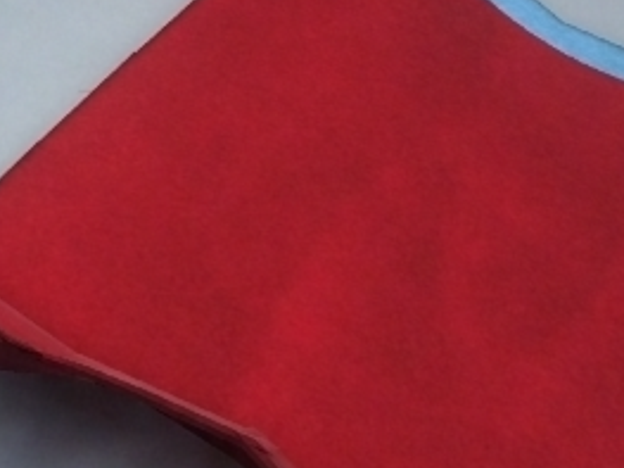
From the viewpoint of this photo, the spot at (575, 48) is 59.6 cm away.
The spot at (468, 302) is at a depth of 47.0 cm.
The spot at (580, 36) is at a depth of 60.3 cm.
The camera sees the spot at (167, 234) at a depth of 44.6 cm.
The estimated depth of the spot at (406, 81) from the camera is 54.3 cm.
